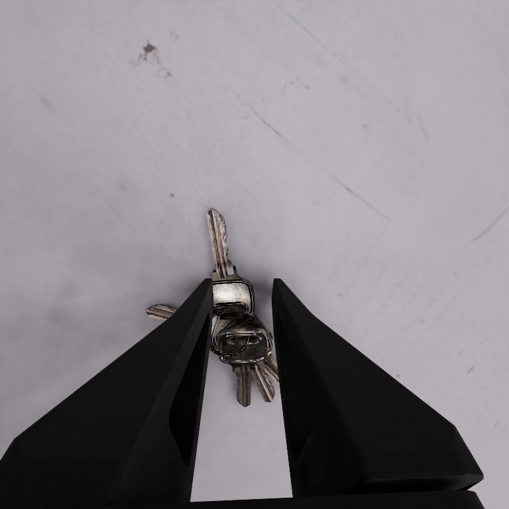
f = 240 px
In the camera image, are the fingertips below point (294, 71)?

yep

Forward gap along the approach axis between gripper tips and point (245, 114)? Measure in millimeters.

29 millimeters

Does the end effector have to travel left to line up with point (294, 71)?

nope

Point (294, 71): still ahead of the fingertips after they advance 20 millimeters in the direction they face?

yep

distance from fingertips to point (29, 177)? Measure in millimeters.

97 millimeters

